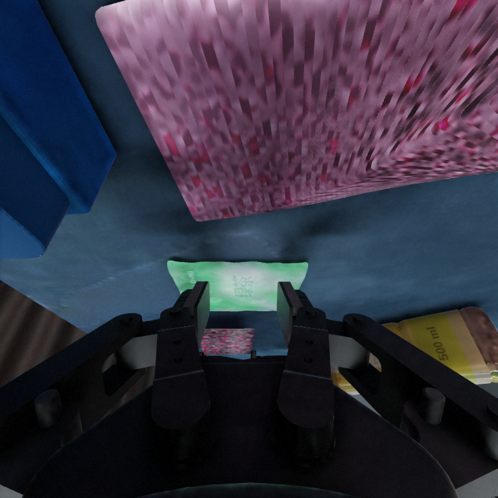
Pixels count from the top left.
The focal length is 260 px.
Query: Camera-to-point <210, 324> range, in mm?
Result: 275 mm
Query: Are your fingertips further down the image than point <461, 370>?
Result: no
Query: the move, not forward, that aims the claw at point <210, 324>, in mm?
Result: left by 36 mm, down by 78 mm
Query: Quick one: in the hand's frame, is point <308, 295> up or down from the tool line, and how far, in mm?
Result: down by 26 mm
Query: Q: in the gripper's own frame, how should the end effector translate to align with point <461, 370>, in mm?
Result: right by 183 mm, down by 86 mm
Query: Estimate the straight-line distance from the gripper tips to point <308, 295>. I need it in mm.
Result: 89 mm
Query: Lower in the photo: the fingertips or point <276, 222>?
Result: the fingertips
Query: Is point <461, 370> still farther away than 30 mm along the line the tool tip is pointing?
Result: yes
